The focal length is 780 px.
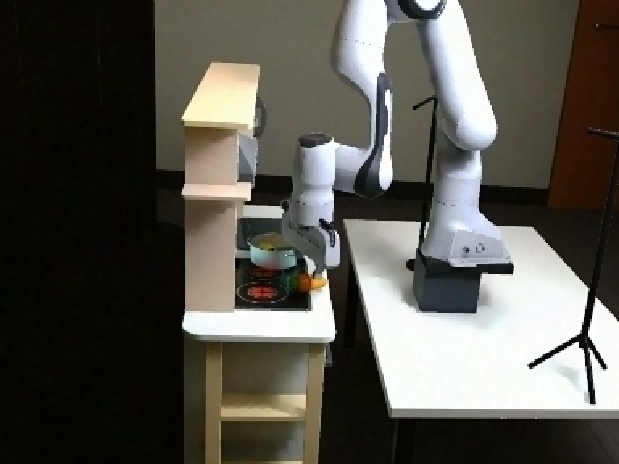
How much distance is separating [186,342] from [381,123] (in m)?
0.595

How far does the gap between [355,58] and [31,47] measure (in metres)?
1.593

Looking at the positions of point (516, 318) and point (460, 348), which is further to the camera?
point (516, 318)

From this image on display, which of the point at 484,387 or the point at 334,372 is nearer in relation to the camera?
the point at 484,387

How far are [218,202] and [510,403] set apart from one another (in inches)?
27.29

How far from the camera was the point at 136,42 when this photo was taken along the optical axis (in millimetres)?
3221

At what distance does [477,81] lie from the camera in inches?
68.07

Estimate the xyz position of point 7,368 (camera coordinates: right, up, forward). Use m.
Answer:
(-0.895, -0.407, 2.402)

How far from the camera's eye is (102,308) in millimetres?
2811

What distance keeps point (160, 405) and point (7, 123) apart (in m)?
1.110

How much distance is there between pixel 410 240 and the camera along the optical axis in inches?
93.58

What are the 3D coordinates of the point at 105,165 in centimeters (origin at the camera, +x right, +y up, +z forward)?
(-83.8, 27.6, 332.1)

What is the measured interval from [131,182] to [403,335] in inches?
75.47

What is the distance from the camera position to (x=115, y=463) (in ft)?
6.523

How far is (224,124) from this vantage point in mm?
1375

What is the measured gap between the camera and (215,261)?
1.539m

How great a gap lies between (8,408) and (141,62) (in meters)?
1.606

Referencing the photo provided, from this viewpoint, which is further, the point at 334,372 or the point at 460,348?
the point at 334,372

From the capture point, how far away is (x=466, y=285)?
1.875m

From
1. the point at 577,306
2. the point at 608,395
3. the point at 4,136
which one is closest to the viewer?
the point at 608,395

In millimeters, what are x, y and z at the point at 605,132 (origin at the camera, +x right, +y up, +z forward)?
(564, 189, 1453)

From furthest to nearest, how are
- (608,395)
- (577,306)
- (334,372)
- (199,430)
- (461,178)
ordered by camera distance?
(334,372) → (577,306) → (461,178) → (199,430) → (608,395)

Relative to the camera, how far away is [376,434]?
215.6cm
